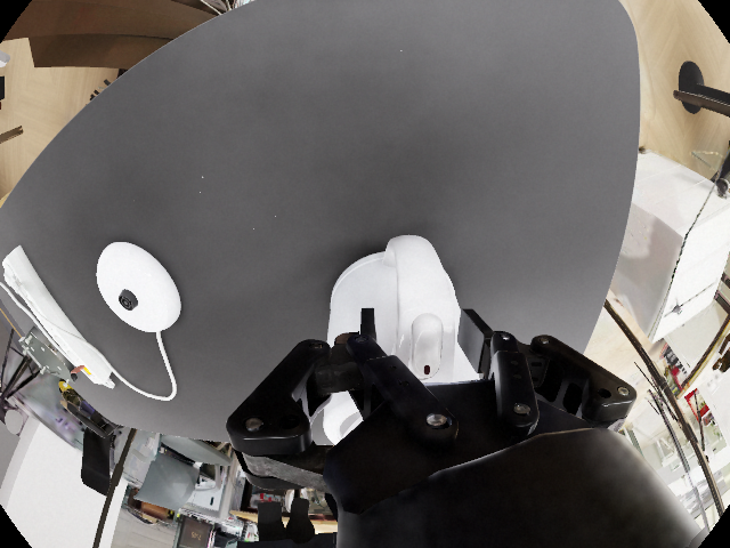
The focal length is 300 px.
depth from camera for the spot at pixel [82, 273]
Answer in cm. 30.1 centimeters
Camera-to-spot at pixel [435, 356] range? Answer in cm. 14.7 centimeters
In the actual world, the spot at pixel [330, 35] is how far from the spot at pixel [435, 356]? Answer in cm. 23.5 centimeters
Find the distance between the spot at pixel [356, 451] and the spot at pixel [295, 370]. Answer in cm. 4.0 centimeters
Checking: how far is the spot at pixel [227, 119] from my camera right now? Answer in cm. 21.1 centimeters
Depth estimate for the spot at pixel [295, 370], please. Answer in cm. 9.7 centimeters
